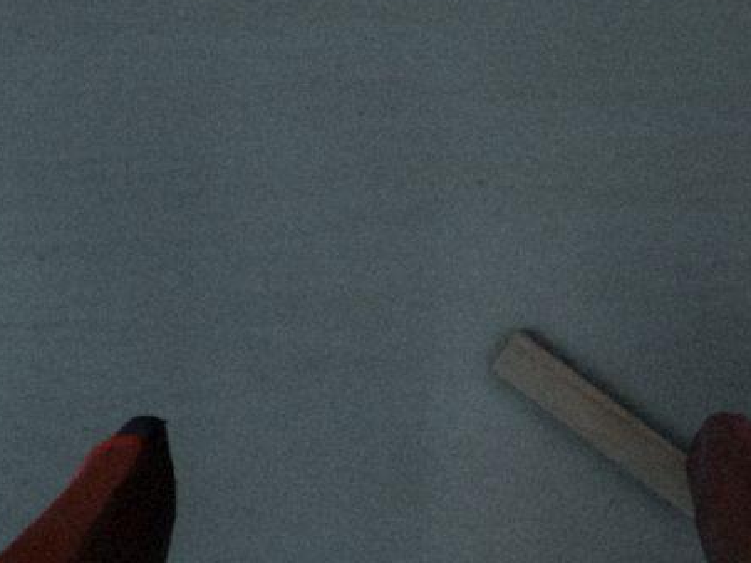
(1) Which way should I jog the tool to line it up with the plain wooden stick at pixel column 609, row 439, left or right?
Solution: right
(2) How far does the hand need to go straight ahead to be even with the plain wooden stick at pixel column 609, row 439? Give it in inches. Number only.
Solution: 4.5
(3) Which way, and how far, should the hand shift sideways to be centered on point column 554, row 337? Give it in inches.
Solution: 2.0 right
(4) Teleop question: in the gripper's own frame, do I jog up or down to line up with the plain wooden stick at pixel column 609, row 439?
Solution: down
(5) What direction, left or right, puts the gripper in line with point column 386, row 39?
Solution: left
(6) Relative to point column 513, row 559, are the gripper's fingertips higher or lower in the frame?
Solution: higher
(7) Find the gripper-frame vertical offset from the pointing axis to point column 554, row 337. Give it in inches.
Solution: 2.9 down
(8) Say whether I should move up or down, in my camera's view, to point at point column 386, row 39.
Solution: up
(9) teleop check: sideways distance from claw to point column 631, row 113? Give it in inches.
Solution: 3.2 right
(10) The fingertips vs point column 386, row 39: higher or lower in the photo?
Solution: lower
